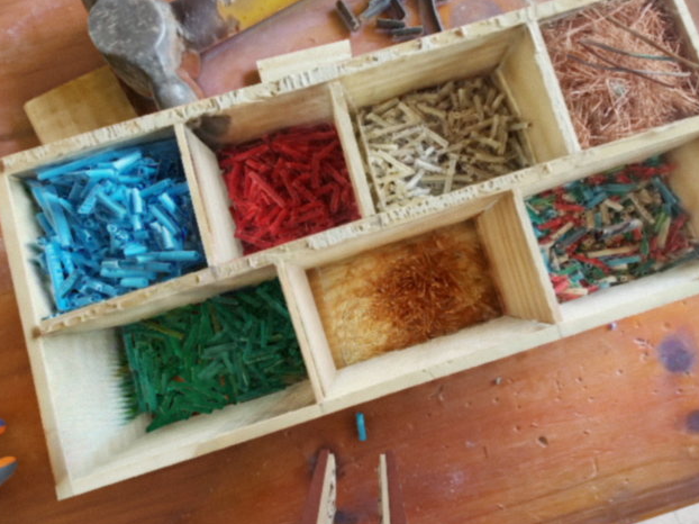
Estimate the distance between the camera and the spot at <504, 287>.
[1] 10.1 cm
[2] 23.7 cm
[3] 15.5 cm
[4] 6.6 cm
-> [3] 15.5 cm
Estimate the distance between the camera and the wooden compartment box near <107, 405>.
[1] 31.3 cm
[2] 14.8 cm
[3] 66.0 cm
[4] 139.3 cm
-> [2] 14.8 cm
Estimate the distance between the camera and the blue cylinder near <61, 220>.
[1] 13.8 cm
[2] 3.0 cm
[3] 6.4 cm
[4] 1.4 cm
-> [1] 13.8 cm
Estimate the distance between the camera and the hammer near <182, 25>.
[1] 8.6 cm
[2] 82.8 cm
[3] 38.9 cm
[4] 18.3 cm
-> [4] 18.3 cm
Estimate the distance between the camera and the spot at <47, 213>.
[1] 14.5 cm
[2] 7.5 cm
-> [1] 14.5 cm
